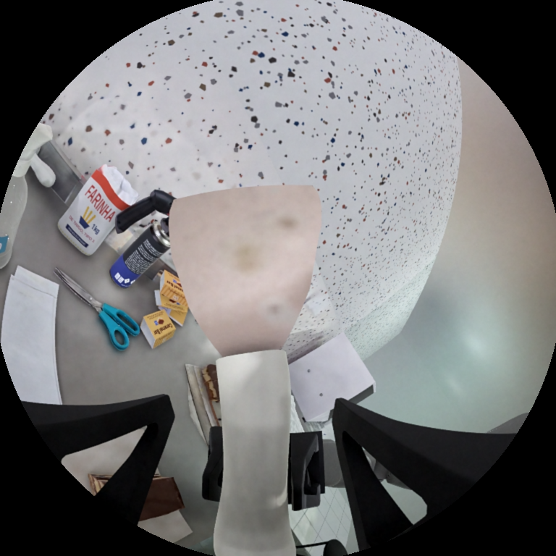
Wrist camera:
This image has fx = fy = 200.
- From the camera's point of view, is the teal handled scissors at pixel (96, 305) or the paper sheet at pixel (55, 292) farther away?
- Farther: the teal handled scissors
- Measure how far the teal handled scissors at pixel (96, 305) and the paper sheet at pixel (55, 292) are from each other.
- I get 9.2 centimeters.
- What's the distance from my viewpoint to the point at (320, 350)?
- Somewhere near 125.1 centimeters.
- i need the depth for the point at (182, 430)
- I'd say 27.3 centimeters.
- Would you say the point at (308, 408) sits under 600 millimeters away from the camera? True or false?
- false
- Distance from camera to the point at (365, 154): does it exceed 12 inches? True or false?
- true
